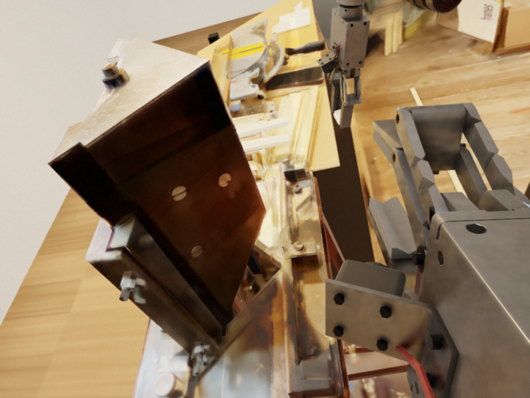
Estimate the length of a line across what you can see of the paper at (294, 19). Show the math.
True span ≈ 11.7 cm
Edge pixels: (278, 24), (309, 16)
Apparent span = √((309 - 278)² + (24 - 16)²) = 32 px
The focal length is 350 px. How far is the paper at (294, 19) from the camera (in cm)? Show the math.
Depth = focal length · true span / apparent span = 350 · 11.7 / 32 = 128.0 cm
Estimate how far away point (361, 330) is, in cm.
13.0
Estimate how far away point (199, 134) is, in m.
0.289
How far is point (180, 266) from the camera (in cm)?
35.3
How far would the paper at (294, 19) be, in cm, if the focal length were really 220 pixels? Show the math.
Depth = focal length · true span / apparent span = 220 · 11.7 / 32 = 80.4 cm
